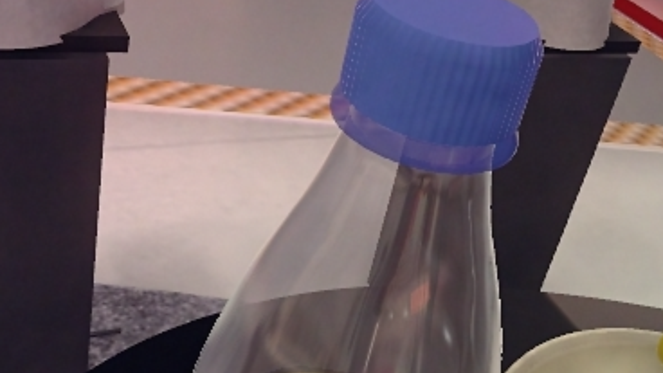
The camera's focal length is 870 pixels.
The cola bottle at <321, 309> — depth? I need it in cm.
14.4 cm.
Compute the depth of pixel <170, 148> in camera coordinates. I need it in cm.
125.1 cm.
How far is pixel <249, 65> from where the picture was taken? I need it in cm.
152.4 cm.
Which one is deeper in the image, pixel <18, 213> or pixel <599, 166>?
Pixel <599, 166>.
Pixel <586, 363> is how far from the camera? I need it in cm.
39.9 cm.
